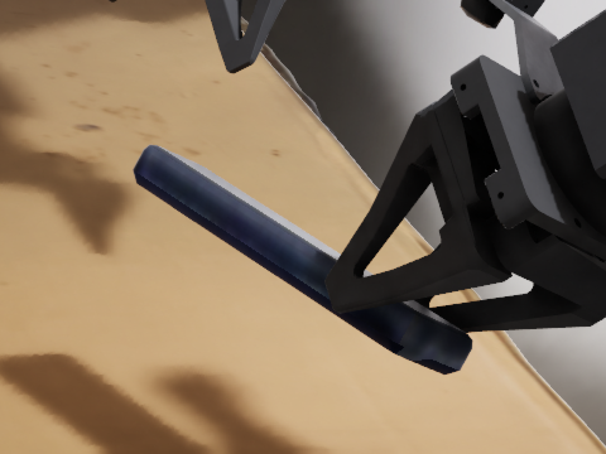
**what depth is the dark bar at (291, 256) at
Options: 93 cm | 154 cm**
93 cm

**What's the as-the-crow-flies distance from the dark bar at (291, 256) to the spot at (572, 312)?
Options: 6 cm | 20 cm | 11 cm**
11 cm

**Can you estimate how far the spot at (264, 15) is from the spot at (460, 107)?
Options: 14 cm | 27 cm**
27 cm

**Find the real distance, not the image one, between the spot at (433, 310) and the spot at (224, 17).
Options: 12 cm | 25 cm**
25 cm

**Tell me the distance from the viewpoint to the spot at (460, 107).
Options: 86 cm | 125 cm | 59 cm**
86 cm

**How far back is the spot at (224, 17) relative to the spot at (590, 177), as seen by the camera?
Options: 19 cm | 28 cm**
28 cm

